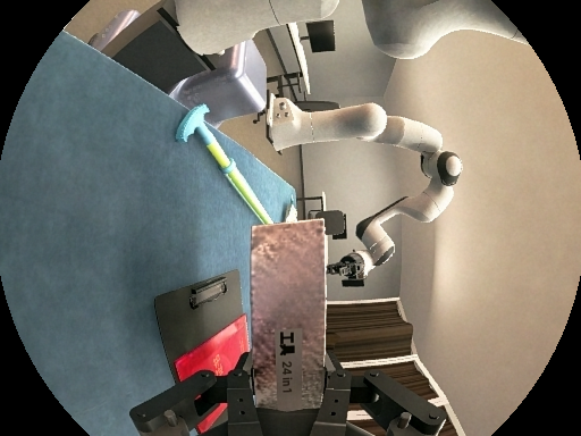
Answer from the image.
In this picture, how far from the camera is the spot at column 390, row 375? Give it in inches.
31.1 inches.
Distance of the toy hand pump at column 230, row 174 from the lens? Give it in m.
0.341 metres.
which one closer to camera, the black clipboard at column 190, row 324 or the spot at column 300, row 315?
The spot at column 300, row 315.
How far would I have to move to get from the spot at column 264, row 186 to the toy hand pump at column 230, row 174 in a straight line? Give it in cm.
24.6 centimetres.
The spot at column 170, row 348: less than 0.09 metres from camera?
No.
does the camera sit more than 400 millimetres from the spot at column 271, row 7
No.
